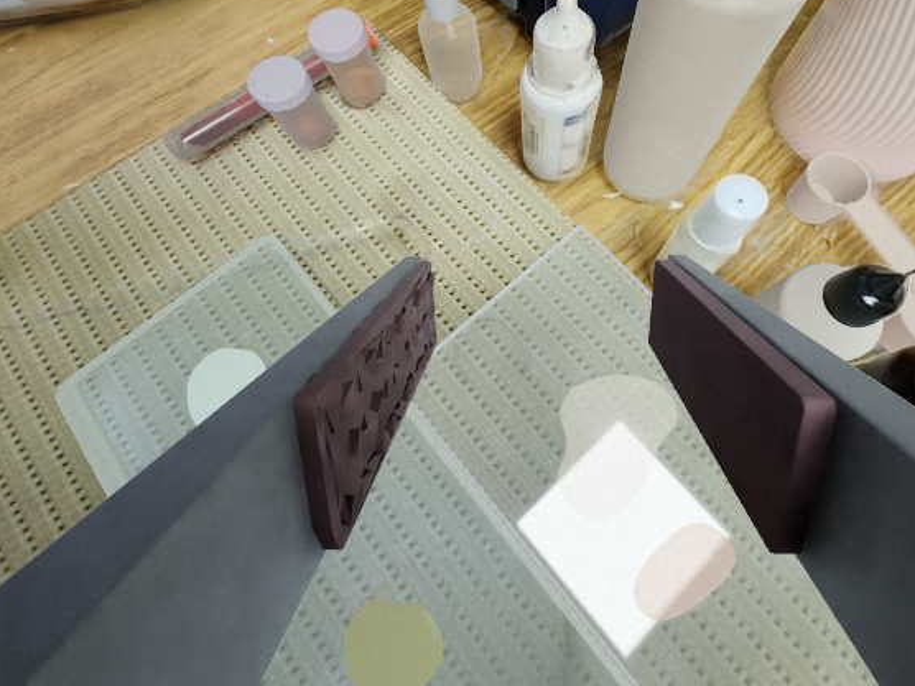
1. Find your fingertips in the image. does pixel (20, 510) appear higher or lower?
Lower
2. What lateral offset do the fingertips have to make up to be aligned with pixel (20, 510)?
Left: 185 millimeters
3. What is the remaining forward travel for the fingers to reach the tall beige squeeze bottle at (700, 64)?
50 millimeters
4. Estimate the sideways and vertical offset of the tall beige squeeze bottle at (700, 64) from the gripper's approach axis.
Right: 45 millimeters, then up: 53 millimeters
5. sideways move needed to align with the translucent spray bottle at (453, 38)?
Left: 35 millimeters
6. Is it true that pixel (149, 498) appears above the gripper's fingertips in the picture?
No
